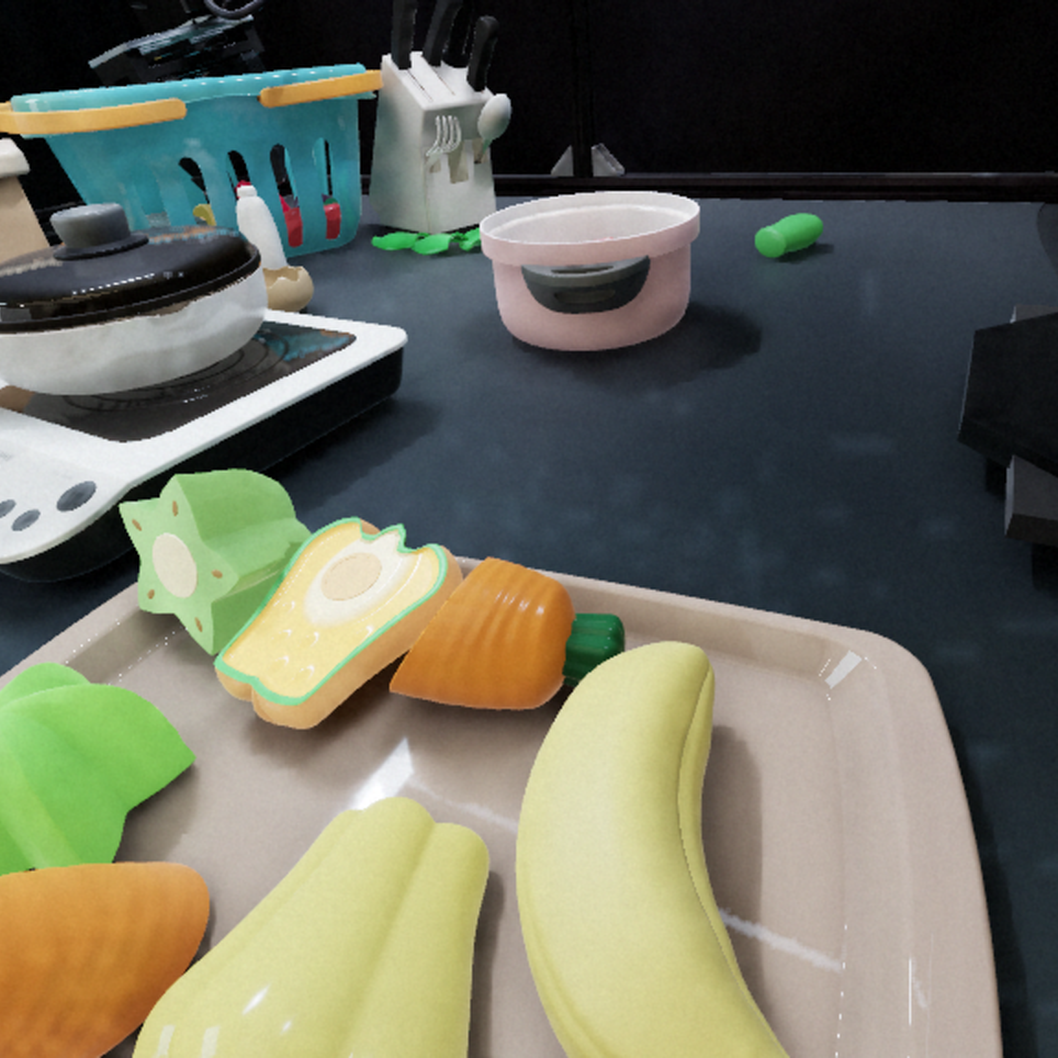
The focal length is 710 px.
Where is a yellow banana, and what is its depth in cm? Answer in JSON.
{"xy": [640, 974], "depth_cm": 9.4}
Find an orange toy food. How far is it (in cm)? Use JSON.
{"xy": [511, 629], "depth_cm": 15.2}
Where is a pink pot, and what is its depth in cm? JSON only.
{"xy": [531, 283], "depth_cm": 33.9}
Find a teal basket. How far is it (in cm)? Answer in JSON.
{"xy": [125, 158], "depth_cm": 48.5}
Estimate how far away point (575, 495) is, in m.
0.256
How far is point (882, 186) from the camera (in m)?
0.610
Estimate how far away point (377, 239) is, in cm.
61.4
